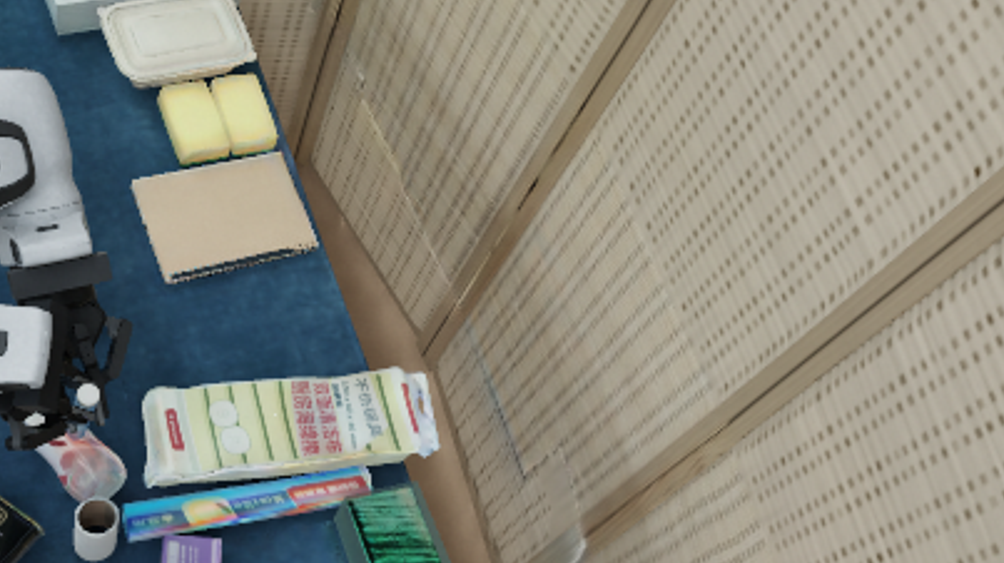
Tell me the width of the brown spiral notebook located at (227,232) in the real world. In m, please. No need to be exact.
0.2
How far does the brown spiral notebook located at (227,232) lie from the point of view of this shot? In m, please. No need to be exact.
1.7
